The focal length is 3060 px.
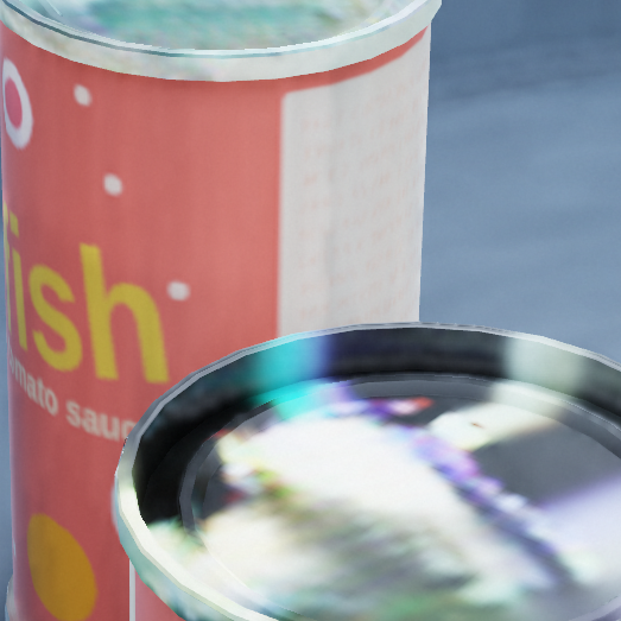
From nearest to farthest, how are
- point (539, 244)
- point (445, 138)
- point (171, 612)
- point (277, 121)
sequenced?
point (171, 612)
point (277, 121)
point (539, 244)
point (445, 138)

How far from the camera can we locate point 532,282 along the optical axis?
18.15 inches

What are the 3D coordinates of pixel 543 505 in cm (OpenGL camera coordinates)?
(1.9, -1.6, -25.1)

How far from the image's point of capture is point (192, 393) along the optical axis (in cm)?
26.0

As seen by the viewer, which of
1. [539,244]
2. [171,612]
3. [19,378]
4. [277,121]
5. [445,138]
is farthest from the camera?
[445,138]

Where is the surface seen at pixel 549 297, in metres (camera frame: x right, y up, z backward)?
(0.036, 0.002, -0.457)

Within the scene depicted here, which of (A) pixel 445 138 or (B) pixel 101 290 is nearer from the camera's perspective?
(B) pixel 101 290

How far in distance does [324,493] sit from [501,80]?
0.277m

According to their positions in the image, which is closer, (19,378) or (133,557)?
(133,557)

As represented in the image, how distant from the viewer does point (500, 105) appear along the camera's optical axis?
0.515m

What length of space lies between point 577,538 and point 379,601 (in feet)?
0.061

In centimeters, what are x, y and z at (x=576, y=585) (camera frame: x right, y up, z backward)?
(2.1, -2.2, -24.1)

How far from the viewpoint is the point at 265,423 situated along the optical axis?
0.856ft

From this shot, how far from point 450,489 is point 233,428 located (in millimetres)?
20

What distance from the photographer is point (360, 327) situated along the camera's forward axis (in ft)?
0.882

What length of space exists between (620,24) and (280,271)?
0.209 meters

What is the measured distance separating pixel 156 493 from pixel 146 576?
0.57 inches

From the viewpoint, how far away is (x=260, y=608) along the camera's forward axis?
9.29 inches

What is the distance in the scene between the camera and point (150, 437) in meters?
0.254

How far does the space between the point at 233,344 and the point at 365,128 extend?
2.8 centimetres

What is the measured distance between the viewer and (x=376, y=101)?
331mm

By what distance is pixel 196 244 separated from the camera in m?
0.331
